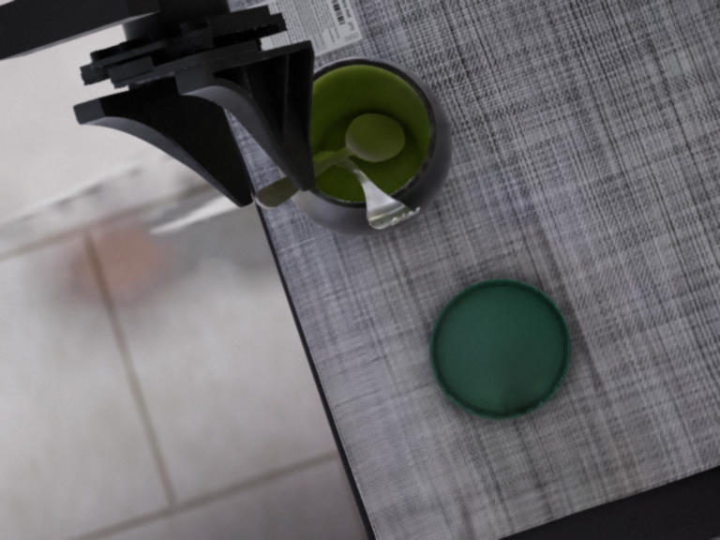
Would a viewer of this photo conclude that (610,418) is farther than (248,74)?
Yes

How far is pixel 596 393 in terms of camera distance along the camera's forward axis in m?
1.120

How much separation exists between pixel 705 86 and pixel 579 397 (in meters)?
0.210

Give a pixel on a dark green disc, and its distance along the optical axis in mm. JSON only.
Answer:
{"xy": [503, 372], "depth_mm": 1121}

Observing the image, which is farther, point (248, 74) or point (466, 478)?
point (466, 478)

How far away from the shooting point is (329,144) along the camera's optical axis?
113.0 centimetres

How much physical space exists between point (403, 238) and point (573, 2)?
7.22 inches

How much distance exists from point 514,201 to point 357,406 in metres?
0.161

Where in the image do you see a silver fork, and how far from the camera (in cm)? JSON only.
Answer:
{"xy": [377, 217], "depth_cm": 100.9}

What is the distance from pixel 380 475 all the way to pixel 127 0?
0.391m

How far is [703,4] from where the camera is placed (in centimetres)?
113.7

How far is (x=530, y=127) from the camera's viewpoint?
1.135 m

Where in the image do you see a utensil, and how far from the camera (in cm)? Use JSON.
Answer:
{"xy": [381, 129], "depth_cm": 112.2}

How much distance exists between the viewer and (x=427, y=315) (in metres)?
1.128

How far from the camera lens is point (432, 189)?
1.054m

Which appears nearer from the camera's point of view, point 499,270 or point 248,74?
point 248,74

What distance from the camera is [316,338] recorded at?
113.0 cm

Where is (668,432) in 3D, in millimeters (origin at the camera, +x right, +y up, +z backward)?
(190, -100, -1116)

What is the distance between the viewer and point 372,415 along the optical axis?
3.688 ft

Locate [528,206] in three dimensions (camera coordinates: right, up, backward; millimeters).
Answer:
(105, 39, -1131)
